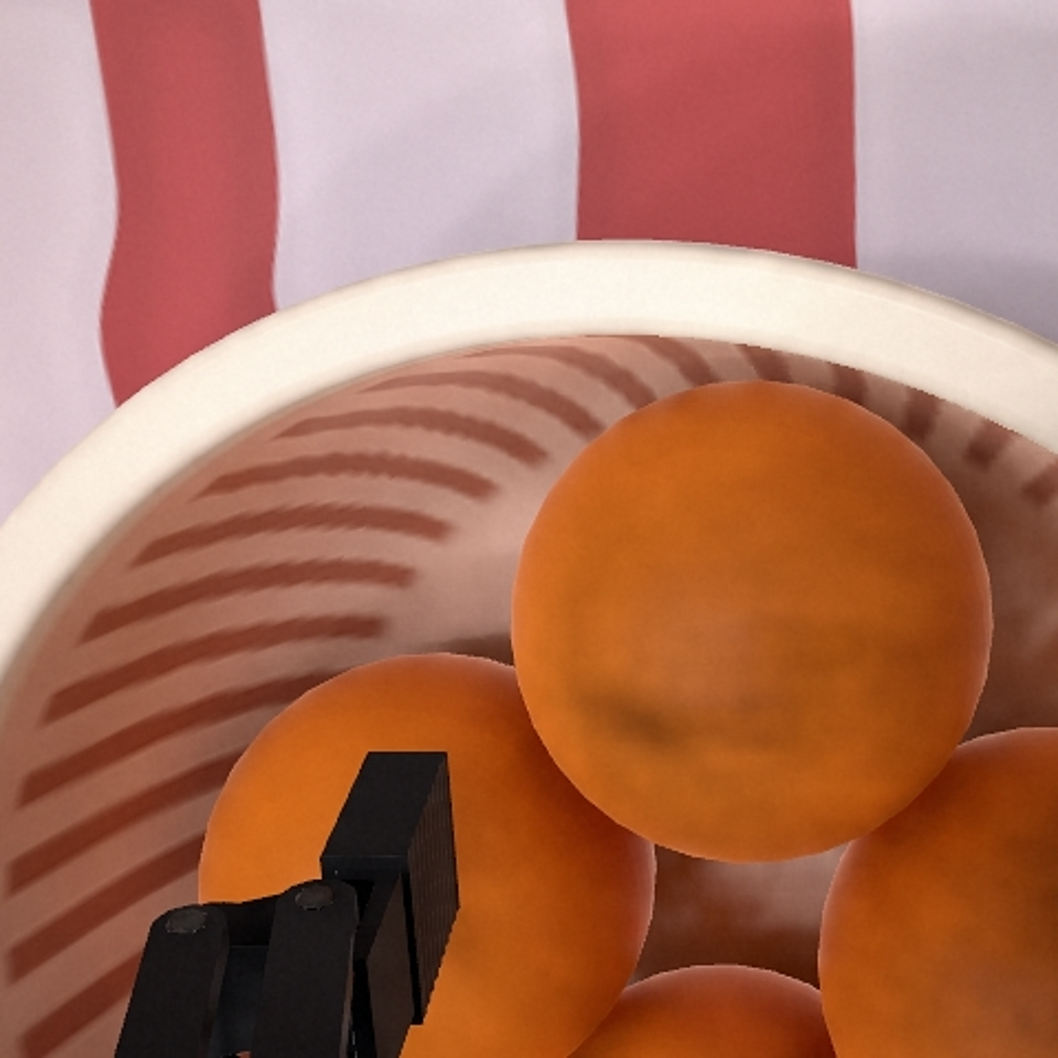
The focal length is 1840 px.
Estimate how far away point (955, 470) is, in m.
0.257
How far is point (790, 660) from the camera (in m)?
0.206
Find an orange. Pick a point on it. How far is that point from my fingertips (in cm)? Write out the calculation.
Where the fingertips would meet: pixel (761, 837), depth ≈ 18.4 cm
Orange: pixel (713, 693), depth ≈ 20.7 cm
Forward = object depth − fingertip depth = 20.7 − 18.4 = 2.3 cm
Right of the fingertips ≈ -0.6 cm
Down from the fingertips ≈ -1.2 cm
Straight-line distance = √(forward² + right² + down²) = √(2.3² + (-0.6)² + (-1.2)²) = 2.7 cm
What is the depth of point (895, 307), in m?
0.176
